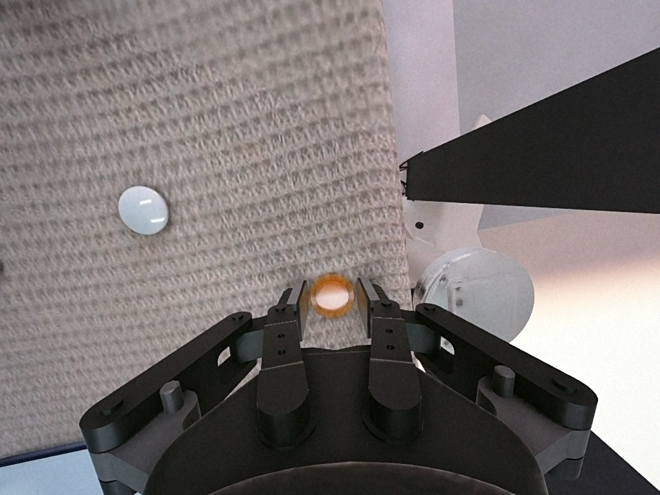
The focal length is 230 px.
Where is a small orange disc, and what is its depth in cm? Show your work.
Position in the image: (327, 285)
Edge pixels: (310, 295), (354, 295)
Size in pixels = 354 − 310 = 44 px
Physical size ≈ 2.9 cm
Distance = focal length × physical size ÷ size in pixels = 230 × 2.9 ÷ 44 = 15.2 cm
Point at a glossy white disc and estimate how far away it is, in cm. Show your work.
Position in the image: (136, 214)
Edge pixels: (127, 226), (159, 194)
Size in pixels = √((159 − 127)² + (226 − 194)²) = 45 px
Physical size ≈ 2.9 cm
Distance = focal length × physical size ÷ size in pixels = 230 × 2.9 ÷ 45 = 14.8 cm
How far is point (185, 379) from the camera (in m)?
0.07
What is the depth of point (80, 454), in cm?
18.4
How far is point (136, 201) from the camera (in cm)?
13.6
